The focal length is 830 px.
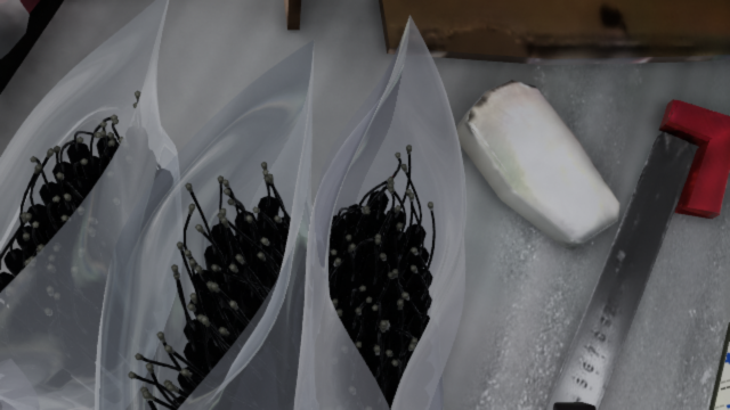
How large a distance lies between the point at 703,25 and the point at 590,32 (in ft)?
0.289

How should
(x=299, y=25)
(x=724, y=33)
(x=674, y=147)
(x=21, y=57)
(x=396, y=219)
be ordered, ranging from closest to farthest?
(x=396, y=219)
(x=21, y=57)
(x=299, y=25)
(x=674, y=147)
(x=724, y=33)

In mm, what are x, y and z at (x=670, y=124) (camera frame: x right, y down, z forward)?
(196, -52, 535)

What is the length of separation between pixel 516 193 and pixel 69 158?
250 millimetres

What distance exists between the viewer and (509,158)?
485 mm

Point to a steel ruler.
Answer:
[585, 355]

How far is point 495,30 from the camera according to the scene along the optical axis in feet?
1.755

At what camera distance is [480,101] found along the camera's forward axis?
493mm

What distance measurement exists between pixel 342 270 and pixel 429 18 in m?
0.224

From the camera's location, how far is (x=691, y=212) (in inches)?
20.69

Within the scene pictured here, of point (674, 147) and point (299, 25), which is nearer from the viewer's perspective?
point (299, 25)

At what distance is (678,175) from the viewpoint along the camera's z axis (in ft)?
1.748

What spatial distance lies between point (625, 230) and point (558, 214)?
55 millimetres

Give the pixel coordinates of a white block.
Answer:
(502,152)

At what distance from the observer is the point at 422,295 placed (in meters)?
0.359

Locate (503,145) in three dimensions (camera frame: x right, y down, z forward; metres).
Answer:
(0.081, -0.035, 0.486)

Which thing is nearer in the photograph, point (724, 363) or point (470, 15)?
point (724, 363)

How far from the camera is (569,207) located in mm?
485

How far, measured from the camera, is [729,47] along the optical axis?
57.2 cm

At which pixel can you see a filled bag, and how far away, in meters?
(397, 317), 0.353 meters

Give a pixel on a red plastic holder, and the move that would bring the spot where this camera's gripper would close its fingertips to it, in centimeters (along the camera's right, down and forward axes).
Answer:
[716, 145], offset (22.1, -8.8, 35.3)
